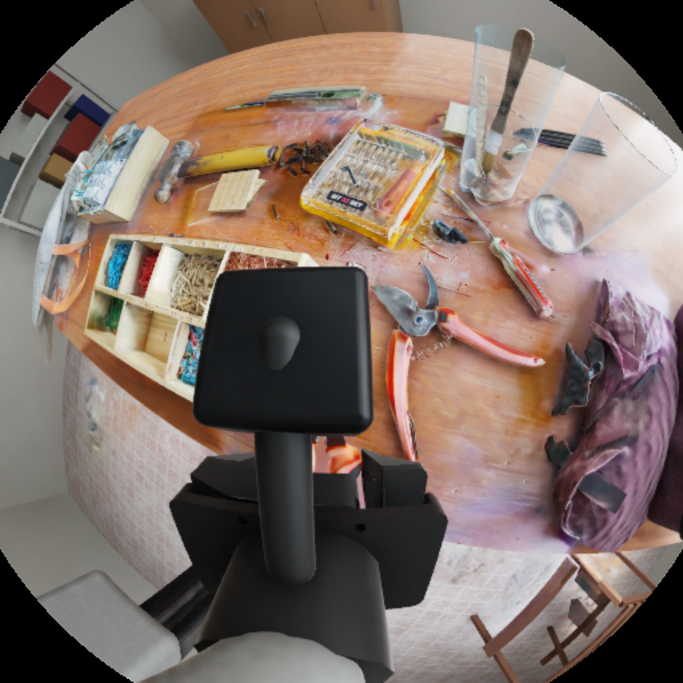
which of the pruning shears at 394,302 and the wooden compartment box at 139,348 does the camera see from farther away The wooden compartment box.
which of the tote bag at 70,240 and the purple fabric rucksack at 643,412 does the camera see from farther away The tote bag.
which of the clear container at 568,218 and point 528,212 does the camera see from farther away Point 528,212.
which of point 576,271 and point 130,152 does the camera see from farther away Point 130,152.
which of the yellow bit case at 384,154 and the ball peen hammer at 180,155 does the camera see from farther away The ball peen hammer.
